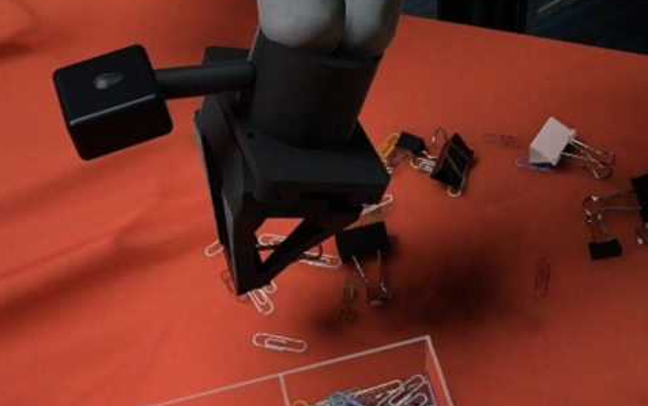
**Please report the distance between the lens and the point at (243, 324).**
0.611m

**I want to know how far the point at (311, 301) is from the point at (576, 294).**
0.156m

**Depth to the point at (192, 224), please.**
0.659m

**What distance is there between the point at (164, 121) and the point at (75, 113)?**
0.036m

**please estimate depth for the point at (177, 176)**
0.684m

**Let me know how far beyond the point at (164, 121) the point at (576, 294) sits along the viewing direction.**
0.155m

**Depth estimate for the point at (75, 113), please.**
0.437m

**From where this photo was taken, how far away is the point at (311, 301)?**
0.616m

